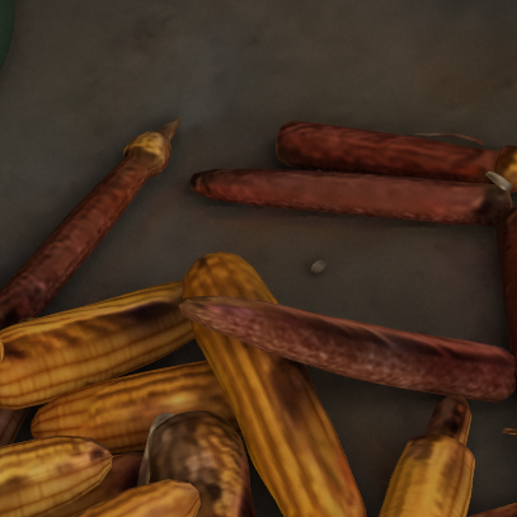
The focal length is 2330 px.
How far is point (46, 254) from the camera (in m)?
1.358
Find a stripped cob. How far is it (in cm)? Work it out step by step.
Pixel: (70, 241)
Opposite edges: (71, 211), (102, 238)
Size in the image = sqrt((102 - 71)**2 + (238 - 211)**2) = 41 px
True size ~ 2.5 cm
Depth = focal length * true size / size in the image = 2330 * 2.5 / 41 = 142.1 cm
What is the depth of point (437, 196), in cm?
132.1
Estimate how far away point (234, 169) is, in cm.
137.6
